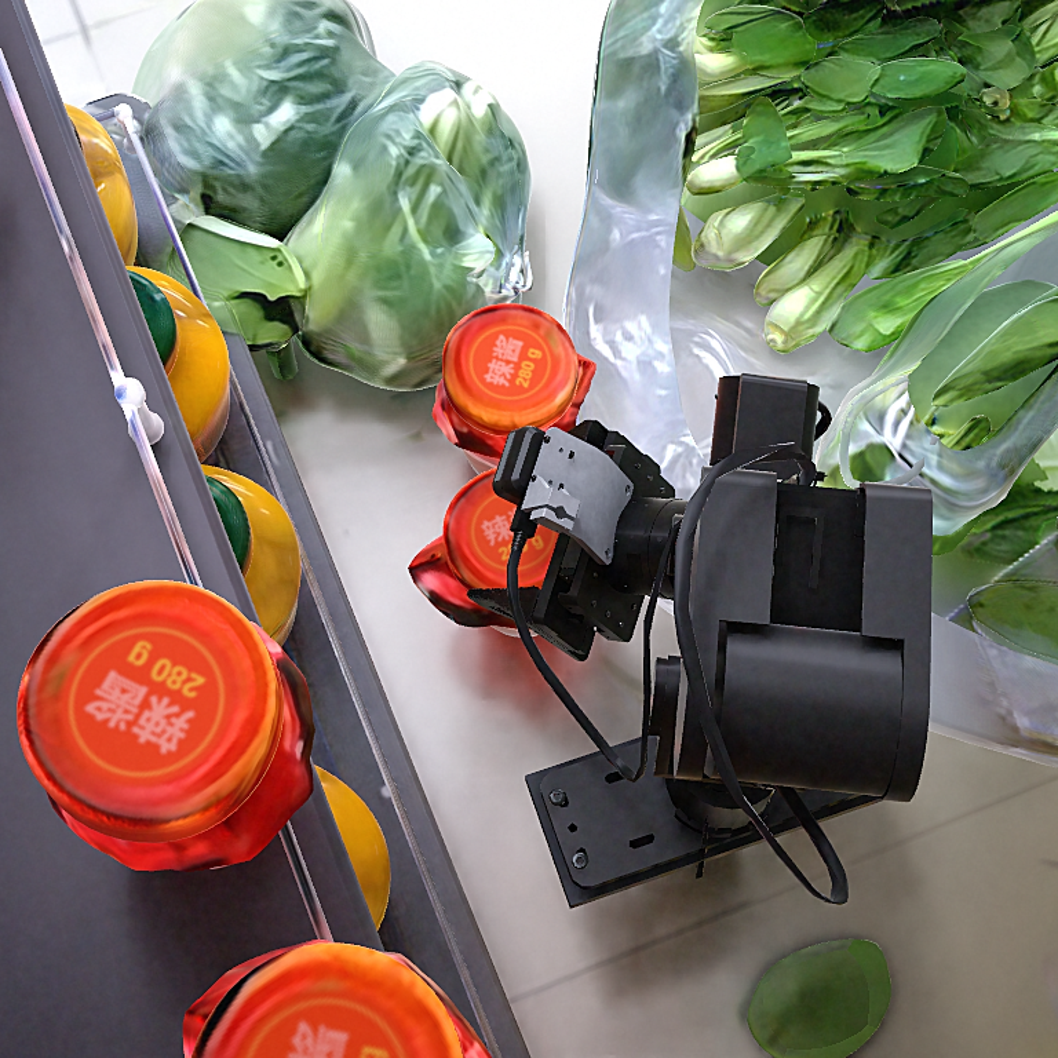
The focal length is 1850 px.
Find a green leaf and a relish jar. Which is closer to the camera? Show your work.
Green leaf: pixel (812, 995), depth ~ 115.1 cm
Relish jar: pixel (186, 737), depth ~ 60.3 cm
Comparison: 60.3 < 115.1
Closer to the camera: relish jar
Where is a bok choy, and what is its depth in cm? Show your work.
Position in the image: (728, 230)
Edge pixels: (691, 252), (795, 217)
Size in pixels = sqrt((795 - 691)**2 + (252 - 217)**2) = 110 px
True size ~ 7.7 cm
Depth = focal length * true size / size in pixels = 1850 * 7.7 / 110 = 129.5 cm
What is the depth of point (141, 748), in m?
0.60
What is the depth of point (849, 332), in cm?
129.1
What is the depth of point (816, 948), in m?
1.16
